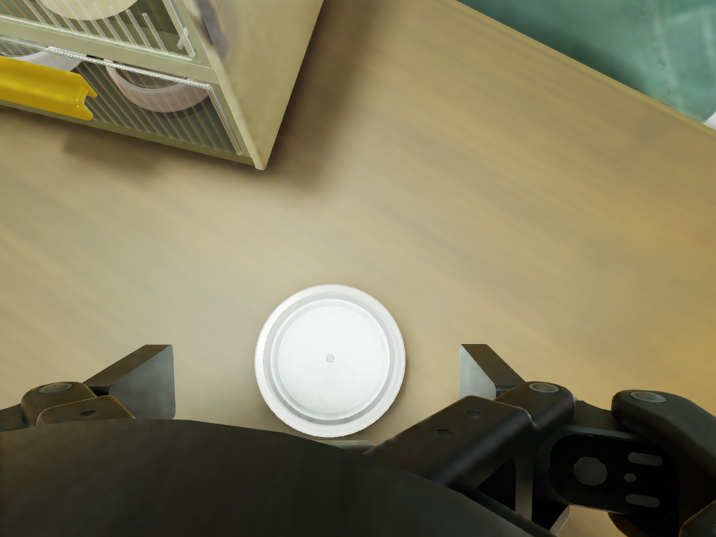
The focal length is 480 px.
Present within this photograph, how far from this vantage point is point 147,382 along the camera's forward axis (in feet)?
0.41

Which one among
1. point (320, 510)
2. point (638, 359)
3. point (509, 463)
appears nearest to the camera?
point (320, 510)

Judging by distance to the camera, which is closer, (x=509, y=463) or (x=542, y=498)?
(x=509, y=463)

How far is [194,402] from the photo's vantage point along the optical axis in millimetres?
246

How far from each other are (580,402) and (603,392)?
0.17m

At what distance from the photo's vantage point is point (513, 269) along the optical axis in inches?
10.45

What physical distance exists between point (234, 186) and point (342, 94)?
8.8 centimetres

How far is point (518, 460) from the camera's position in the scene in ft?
0.25

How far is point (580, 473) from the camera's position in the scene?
0.302 ft

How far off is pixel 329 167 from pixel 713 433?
0.768ft

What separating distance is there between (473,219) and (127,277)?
0.642 feet

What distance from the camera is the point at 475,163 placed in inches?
11.12

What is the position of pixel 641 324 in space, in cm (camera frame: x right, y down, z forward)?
(15.2, 3.0, 25.7)

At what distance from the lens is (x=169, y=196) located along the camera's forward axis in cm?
27.7

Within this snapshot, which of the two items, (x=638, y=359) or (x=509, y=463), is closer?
(x=509, y=463)

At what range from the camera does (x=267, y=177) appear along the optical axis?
28.0cm

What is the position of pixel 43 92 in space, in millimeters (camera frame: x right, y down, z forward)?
(-148, -83, 225)
